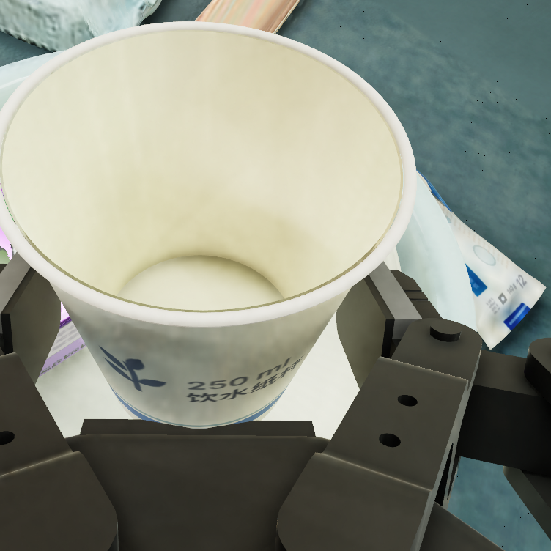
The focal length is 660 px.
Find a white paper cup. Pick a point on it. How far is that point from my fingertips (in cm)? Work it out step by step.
Where the fingertips would meet: at (200, 285), depth ≈ 15.5 cm
White paper cup: at (257, 187), depth ≈ 16.9 cm
Forward = object depth − fingertip depth = 16.9 − 15.5 = 1.4 cm
Right of the fingertips ≈ 1.4 cm
Down from the fingertips ≈ -2.4 cm
Total distance = √(forward² + right² + down²) = √(1.4² + 1.4² + (-2.4)²) = 3.1 cm
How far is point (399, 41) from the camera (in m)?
0.495
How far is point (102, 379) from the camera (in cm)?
25.7
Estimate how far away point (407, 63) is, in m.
0.481
